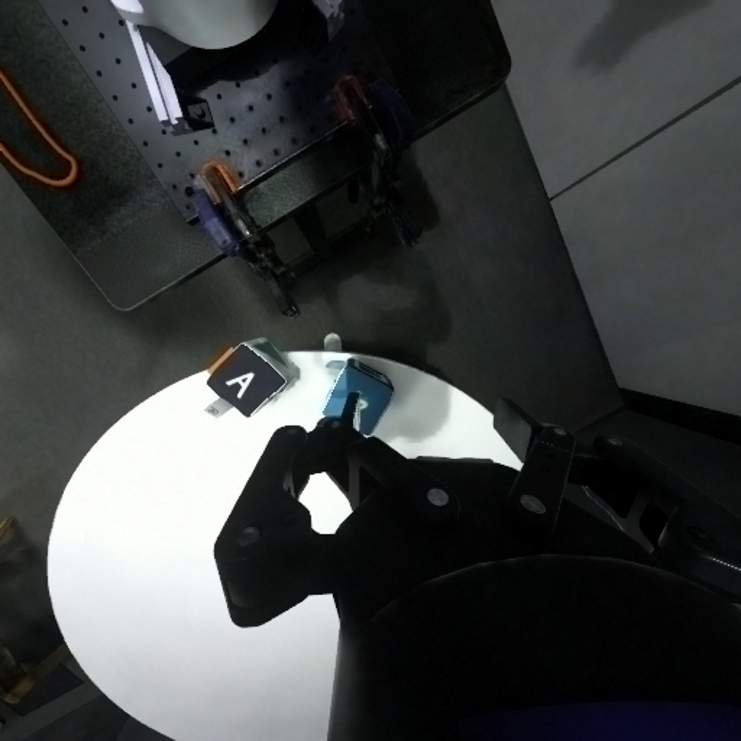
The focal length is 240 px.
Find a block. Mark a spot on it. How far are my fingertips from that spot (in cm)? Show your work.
Where the fingertips would meet: at (425, 398), depth ≈ 16.7 cm
Block: at (265, 372), depth ≈ 31.9 cm
Ahead = object depth - fingertip depth = 31.9 - 16.7 = 15.2 cm
Right of the fingertips ≈ -17.4 cm
Down from the fingertips ≈ -1.6 cm
Straight-line distance = sqrt(ahead^2 + right^2 + down^2) = sqrt(15.2^2 + (-17.4)^2 + (-1.6)^2) = 23.2 cm
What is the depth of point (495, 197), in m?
1.06
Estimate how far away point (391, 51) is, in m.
0.29
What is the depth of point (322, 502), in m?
0.45
